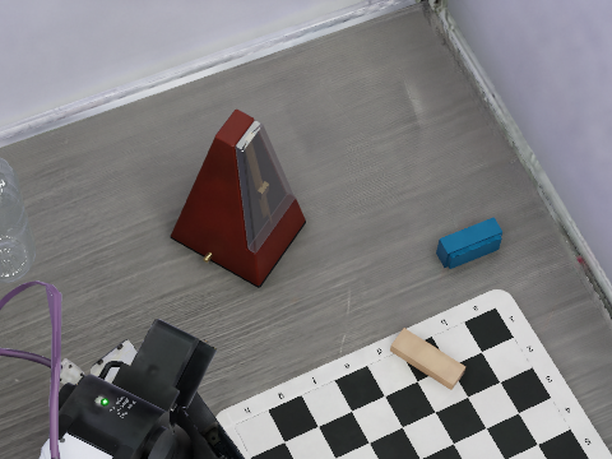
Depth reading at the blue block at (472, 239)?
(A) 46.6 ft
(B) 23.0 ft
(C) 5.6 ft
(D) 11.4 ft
(C) 5.6 ft
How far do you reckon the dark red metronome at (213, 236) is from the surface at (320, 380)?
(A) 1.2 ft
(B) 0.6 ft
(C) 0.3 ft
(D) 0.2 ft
(B) 0.6 ft
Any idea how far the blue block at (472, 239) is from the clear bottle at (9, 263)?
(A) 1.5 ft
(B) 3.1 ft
(A) 1.5 ft
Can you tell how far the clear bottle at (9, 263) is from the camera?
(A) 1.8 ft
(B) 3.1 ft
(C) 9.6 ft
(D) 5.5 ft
(D) 5.5 ft
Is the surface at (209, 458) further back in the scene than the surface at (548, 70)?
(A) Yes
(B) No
(B) No
